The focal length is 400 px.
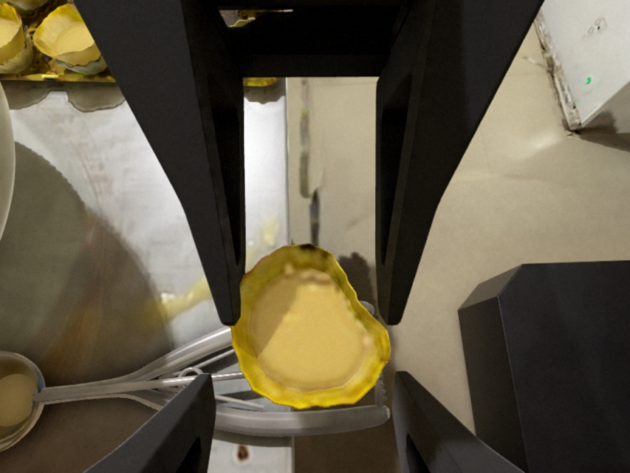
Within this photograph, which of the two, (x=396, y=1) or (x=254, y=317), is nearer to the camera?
(x=396, y=1)

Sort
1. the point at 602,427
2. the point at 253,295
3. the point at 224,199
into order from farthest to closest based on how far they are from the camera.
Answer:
the point at 602,427 > the point at 253,295 > the point at 224,199

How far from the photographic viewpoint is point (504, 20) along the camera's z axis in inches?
2.78

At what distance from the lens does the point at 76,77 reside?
0.246m

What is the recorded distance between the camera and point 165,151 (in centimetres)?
8.0

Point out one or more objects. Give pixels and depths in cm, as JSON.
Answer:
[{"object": "filled baking cup", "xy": [301, 312], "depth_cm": 11.3}]

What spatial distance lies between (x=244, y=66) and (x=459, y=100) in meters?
0.074

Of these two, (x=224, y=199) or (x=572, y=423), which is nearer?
(x=224, y=199)

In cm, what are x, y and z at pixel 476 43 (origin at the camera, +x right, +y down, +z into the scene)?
(2.9, -3.5, 7.2)

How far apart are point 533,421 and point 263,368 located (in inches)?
29.68

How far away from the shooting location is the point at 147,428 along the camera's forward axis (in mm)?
75

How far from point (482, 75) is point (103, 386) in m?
0.195

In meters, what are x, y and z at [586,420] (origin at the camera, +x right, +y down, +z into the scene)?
(0.469, 0.318, 0.688)

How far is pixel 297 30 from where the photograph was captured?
11.4 centimetres

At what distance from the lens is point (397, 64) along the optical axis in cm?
10.0

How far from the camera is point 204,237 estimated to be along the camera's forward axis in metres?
0.088

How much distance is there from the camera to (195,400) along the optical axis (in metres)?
0.088
